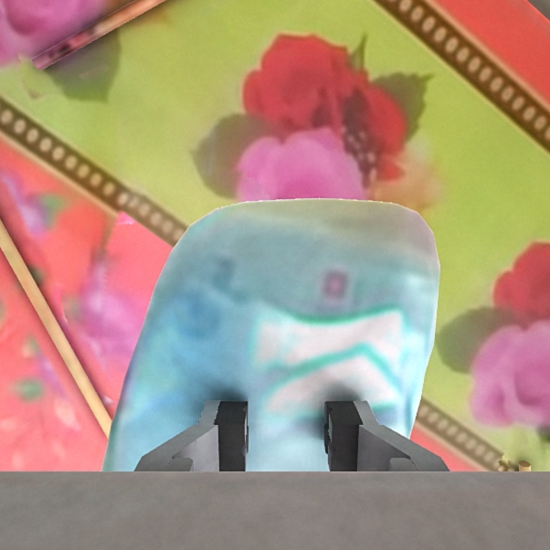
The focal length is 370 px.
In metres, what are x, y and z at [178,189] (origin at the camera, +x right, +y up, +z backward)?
(-0.070, 0.062, -0.266)

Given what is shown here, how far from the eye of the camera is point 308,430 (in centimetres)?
12.9

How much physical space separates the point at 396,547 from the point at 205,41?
0.286 metres

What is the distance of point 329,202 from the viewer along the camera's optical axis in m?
0.128

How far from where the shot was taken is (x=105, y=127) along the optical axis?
0.258 m

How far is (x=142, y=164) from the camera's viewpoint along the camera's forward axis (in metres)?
0.263

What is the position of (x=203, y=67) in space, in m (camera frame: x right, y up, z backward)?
(-0.049, 0.143, -0.252)

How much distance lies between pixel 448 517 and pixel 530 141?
0.284 meters

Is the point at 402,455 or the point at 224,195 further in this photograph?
the point at 224,195

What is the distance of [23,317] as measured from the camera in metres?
0.282

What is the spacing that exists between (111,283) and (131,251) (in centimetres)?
2.9

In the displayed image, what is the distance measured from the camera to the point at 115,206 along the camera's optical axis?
0.268 m

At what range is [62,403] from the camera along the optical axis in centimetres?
29.5

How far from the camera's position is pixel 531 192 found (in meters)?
0.268

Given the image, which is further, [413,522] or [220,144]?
[220,144]

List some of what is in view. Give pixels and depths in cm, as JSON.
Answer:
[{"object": "long thin stick", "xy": [18, 260], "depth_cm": 26.8}]

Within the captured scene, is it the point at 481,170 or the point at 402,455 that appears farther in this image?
the point at 481,170
